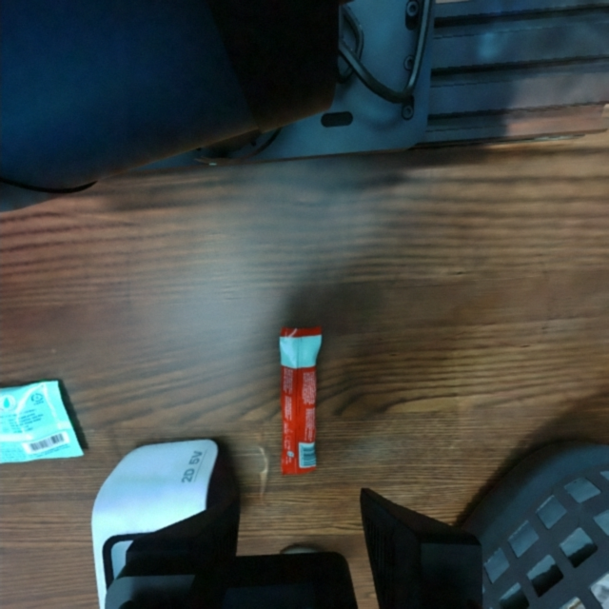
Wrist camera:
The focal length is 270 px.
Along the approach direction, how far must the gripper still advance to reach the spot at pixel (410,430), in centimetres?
Approx. 8.5 cm.
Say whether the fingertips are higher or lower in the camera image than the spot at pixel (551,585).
In the camera image, the fingertips appear higher than the spot at pixel (551,585).
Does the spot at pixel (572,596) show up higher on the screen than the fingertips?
No.
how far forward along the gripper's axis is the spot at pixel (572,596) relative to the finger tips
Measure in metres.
0.017 m or so.
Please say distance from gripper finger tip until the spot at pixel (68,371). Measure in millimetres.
I'd put it at 217 mm.
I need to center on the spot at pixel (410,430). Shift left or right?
That's right.
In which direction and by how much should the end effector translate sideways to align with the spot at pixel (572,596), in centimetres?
Approximately 17.1 cm to the right.
